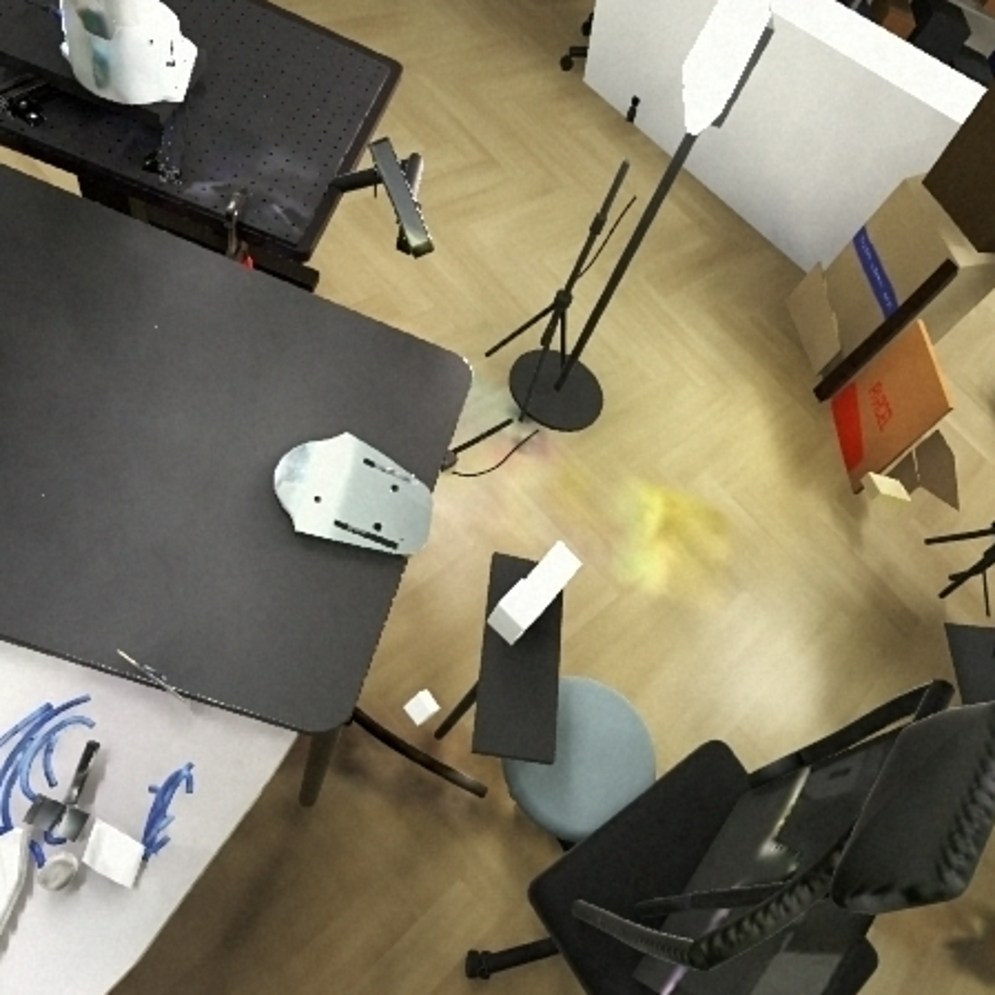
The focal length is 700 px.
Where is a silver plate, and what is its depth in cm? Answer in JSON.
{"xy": [329, 479], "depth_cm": 99.8}
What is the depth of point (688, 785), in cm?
125.2
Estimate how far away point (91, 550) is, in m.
0.874
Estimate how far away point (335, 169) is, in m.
1.292
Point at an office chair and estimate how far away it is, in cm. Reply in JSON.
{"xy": [803, 845], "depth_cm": 98.2}
